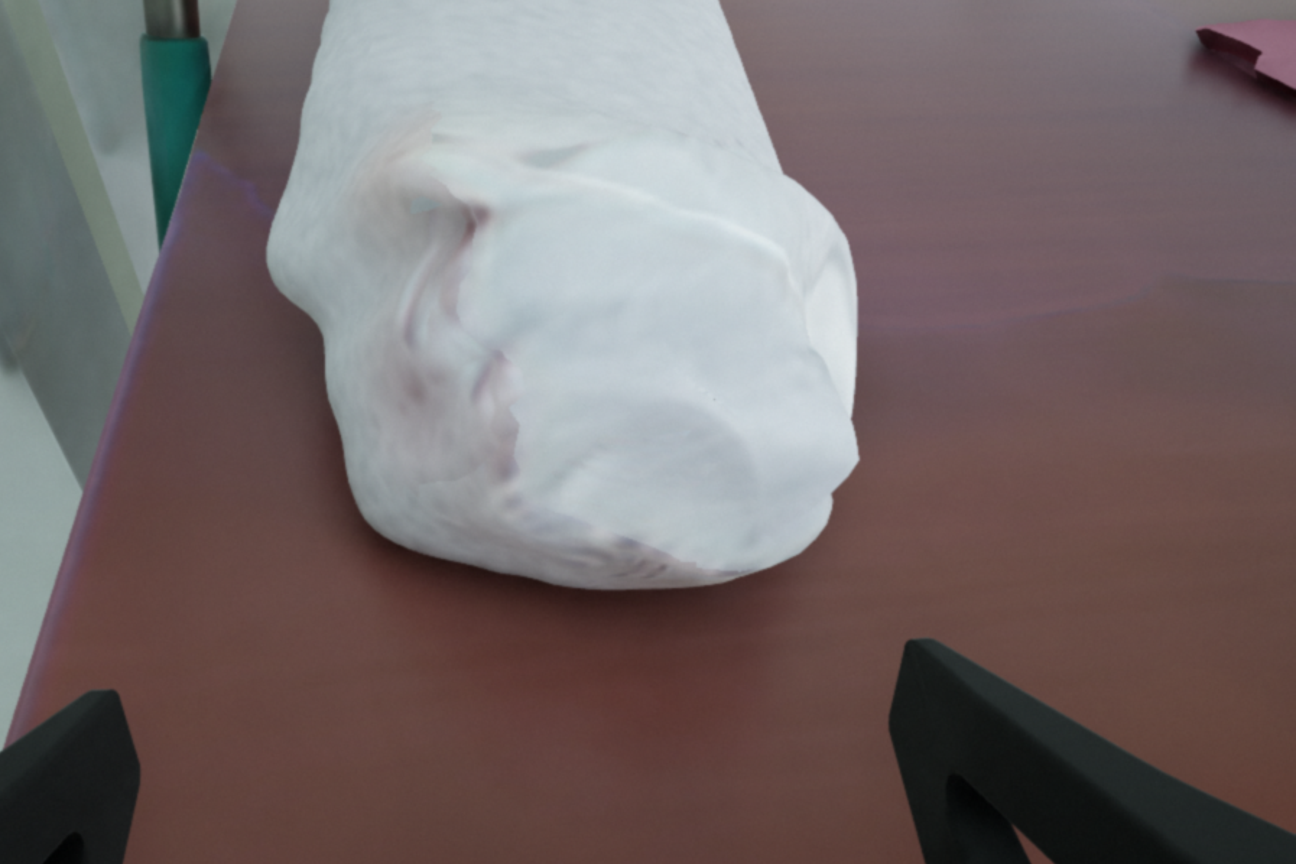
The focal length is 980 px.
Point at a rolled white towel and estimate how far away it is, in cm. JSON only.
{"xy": [499, 130], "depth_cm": 18.2}
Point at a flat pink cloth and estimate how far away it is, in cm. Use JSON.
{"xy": [1264, 62], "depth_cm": 40.1}
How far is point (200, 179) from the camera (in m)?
0.343
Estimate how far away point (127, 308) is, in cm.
63.2
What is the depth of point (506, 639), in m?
0.213
